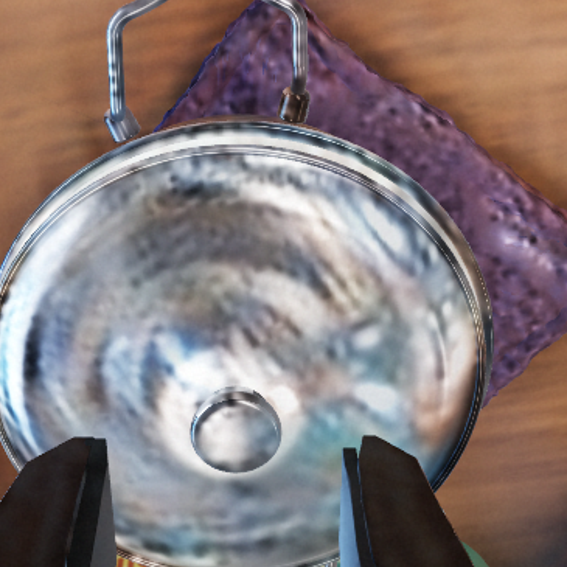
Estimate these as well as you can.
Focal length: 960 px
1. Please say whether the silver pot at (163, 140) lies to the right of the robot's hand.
No
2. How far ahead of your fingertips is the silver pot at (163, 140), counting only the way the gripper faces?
3.9 cm
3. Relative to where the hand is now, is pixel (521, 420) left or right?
Right
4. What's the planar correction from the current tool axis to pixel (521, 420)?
Right: 7.5 cm / down: 4.7 cm
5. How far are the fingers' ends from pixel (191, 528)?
4.2 cm
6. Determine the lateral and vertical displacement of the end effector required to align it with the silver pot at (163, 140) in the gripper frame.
Left: 1.2 cm / up: 4.7 cm
